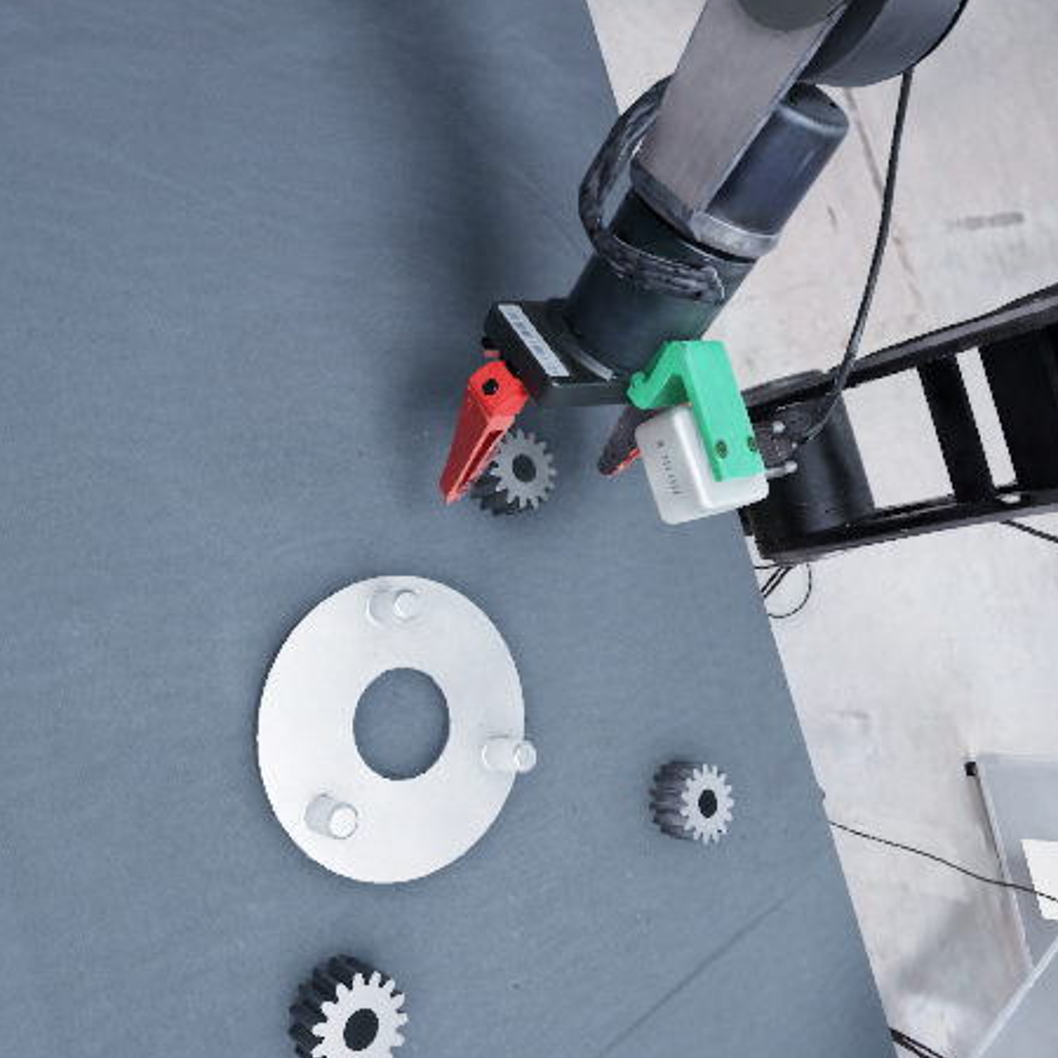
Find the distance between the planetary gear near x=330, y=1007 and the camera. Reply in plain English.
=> 334 millimeters, roughly.
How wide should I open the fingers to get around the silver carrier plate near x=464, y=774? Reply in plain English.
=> Around 137 millimeters across.
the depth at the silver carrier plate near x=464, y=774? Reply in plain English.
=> Looks like 406 millimeters.
